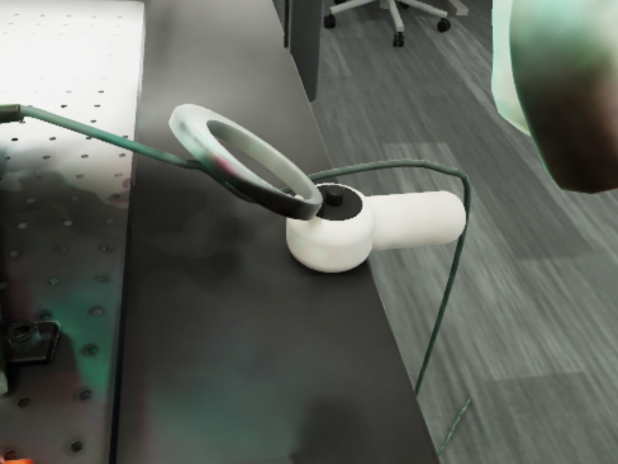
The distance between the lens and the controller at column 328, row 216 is 31.1 centimeters.
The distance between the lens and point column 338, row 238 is 30.8 centimeters.
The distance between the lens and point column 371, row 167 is 40.0 centimeters.
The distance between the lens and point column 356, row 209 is 31.8 centimeters.
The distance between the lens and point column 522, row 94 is 11.1 centimeters.
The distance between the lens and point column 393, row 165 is 40.1 centimeters.
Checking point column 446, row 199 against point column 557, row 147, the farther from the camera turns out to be point column 446, row 199.
